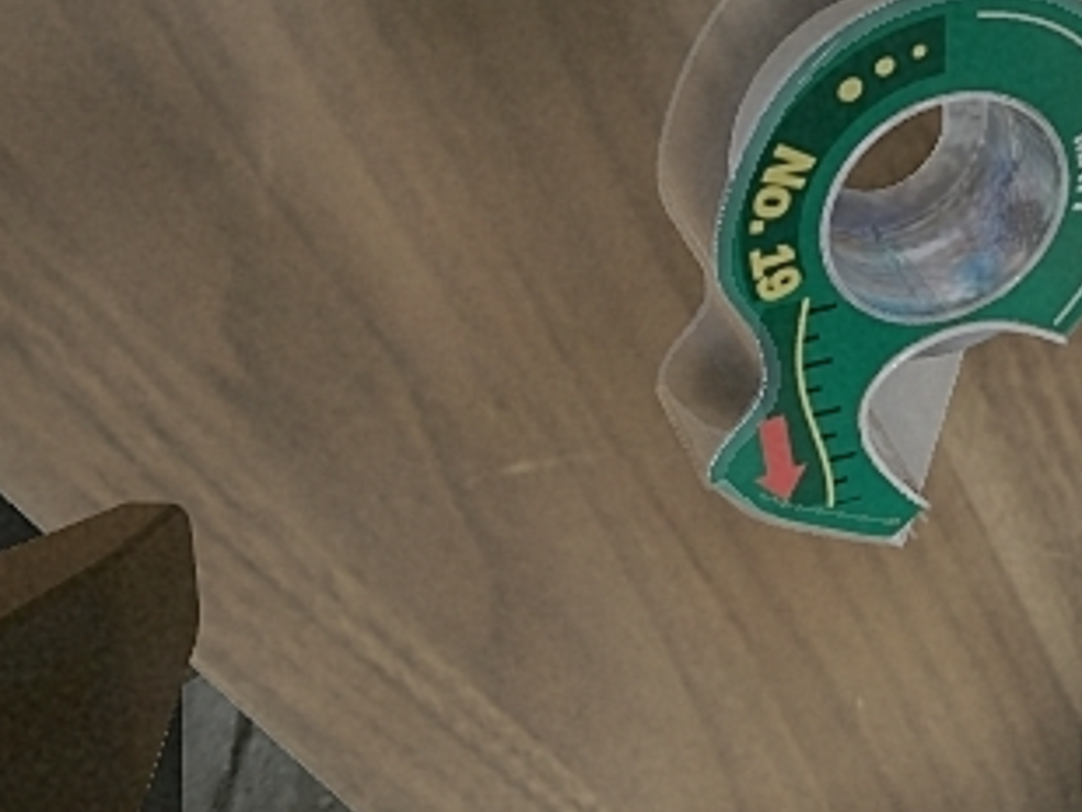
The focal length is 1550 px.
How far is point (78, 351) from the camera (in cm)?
18.7
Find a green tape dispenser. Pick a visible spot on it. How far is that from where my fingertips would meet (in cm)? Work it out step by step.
Where the fingertips would meet: at (806, 585), depth: about 10.9 cm
Green tape dispenser: at (807, 295), depth: about 18.2 cm
Ahead = object depth - fingertip depth = 18.2 - 10.9 = 7.3 cm
Right of the fingertips: about 0.7 cm
Down from the fingertips: about -2.0 cm
Distance = sqrt(ahead^2 + right^2 + down^2) = sqrt(7.3^2 + 0.7^2 + (-2.0)^2) = 7.6 cm
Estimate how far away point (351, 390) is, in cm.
20.0
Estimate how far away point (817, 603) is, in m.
0.24
